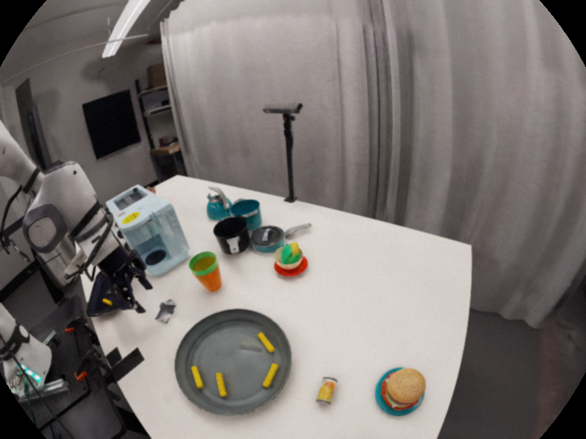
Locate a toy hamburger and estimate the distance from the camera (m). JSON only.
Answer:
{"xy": [410, 389], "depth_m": 0.259}

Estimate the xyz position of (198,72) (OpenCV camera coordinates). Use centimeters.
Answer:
(-81.1, -127.1, 155.7)

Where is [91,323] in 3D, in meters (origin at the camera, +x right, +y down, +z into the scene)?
(-1.684, 0.869, 1.223)

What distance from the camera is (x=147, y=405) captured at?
0.30m

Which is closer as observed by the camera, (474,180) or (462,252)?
(462,252)

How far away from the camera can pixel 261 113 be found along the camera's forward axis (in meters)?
1.43

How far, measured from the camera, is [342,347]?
16.37 inches

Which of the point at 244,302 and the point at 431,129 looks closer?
the point at 244,302

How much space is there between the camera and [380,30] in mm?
732

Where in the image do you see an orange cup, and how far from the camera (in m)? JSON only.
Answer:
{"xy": [211, 279], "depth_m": 0.547}

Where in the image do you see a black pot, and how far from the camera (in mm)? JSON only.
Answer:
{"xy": [231, 238], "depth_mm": 666}

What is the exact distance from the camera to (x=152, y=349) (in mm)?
423

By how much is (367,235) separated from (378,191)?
0.55 m

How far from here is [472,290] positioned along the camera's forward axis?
3.368ft

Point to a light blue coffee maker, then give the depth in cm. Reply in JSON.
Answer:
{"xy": [144, 233], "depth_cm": 56.9}

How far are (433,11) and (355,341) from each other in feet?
4.12

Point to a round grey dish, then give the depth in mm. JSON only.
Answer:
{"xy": [238, 346], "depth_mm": 434}

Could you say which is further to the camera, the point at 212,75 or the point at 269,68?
the point at 212,75

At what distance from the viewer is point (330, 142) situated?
1.25m

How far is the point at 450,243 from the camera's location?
624 mm

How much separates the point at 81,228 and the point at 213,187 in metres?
0.63

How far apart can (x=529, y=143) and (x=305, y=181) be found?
1328 millimetres
